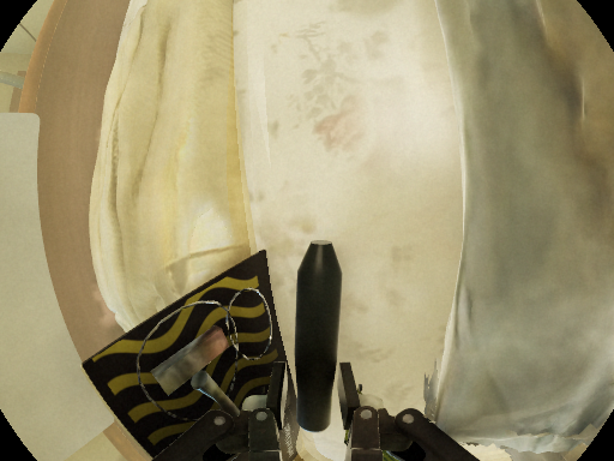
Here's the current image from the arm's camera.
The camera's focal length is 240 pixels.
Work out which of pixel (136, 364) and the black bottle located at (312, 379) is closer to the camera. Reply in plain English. When pixel (136, 364) and the black bottle located at (312, 379) are compared by distance to the camera, the closer is pixel (136, 364).
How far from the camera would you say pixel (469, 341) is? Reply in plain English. From where the picture was taken, pixel (469, 341) is about 5 cm away.
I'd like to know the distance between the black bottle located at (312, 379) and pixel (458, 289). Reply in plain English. The black bottle located at (312, 379) and pixel (458, 289) are 10 cm apart.
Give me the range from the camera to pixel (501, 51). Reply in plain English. The range from the camera to pixel (501, 51) is 3 cm.
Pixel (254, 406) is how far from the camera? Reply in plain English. Pixel (254, 406) lies at roughly 9 cm from the camera.
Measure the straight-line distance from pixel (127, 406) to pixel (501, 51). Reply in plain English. Measured in 3D, the distance from pixel (127, 406) to pixel (501, 51) is 17 cm.
